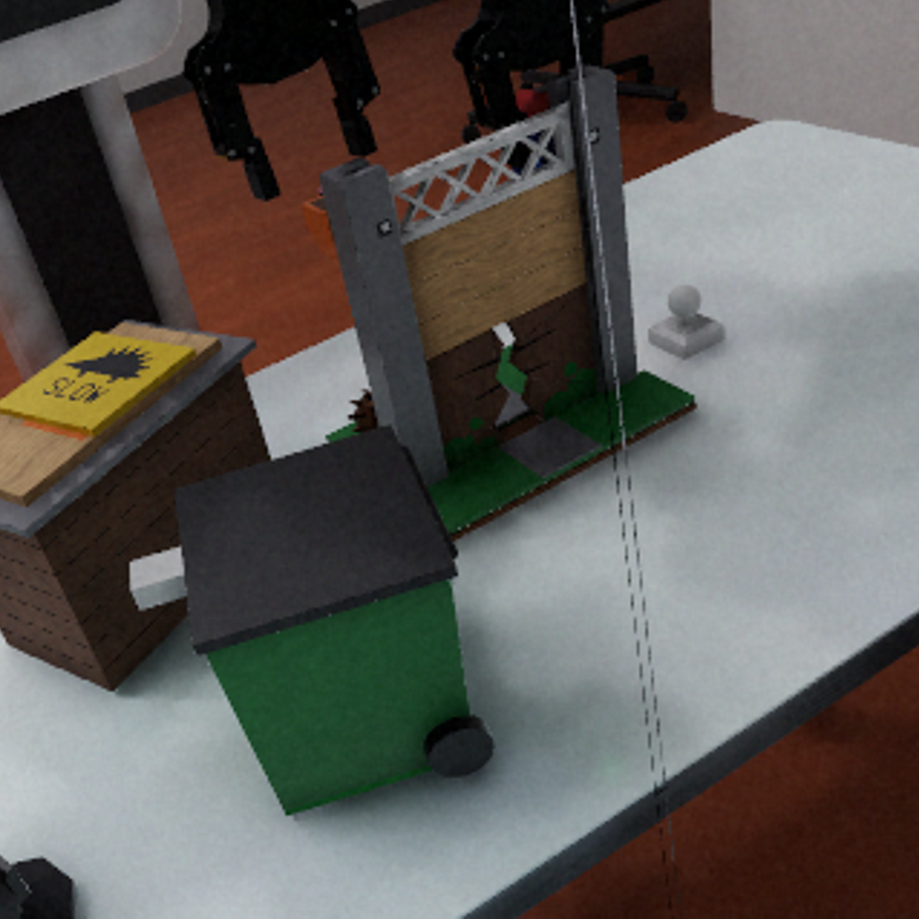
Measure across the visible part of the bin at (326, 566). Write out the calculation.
Actual size ≈ 15.4 cm
Edges: (262, 464), (360, 792)
Apparent size = sqrt((360 - 262)^2 + (792 - 464)^2) = 342 px
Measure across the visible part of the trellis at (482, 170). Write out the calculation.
Actual size ≈ 3.9 cm
Edges: (470, 141), (496, 204)
Apparent size = sqrt((496 - 470)^2 + (204 - 141)^2) = 68 px
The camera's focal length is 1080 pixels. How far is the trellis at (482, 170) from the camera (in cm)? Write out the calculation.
Distance = focal length * actual size / apparent size = 1080 * 3.9 / 68 = 61.9 cm
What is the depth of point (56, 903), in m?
0.47
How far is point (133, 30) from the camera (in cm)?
75.0
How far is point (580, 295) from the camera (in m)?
0.65
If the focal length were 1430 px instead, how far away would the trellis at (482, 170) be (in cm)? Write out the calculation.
Distance = focal length * actual size / apparent size = 1430 * 3.9 / 68 = 82.0 cm
